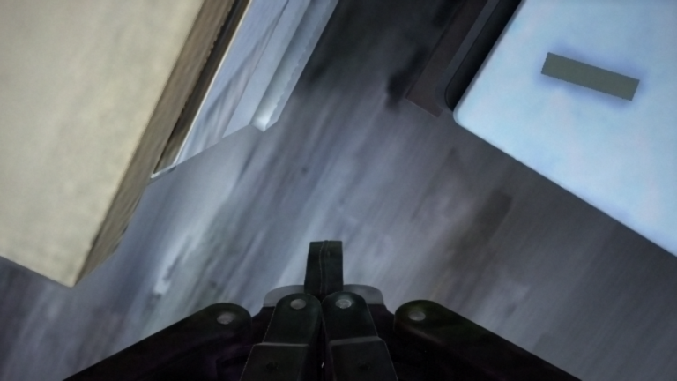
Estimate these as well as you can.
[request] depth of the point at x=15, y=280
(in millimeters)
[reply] 1065mm.
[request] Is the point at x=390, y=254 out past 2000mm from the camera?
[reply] No
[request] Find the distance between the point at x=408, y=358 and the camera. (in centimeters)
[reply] Somewhere near 12.1cm.
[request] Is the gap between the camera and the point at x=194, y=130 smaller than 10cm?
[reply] No
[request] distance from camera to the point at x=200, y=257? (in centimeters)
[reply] Roughly 106.5cm from the viewpoint.
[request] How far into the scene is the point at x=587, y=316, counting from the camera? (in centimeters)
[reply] Around 112.0cm.
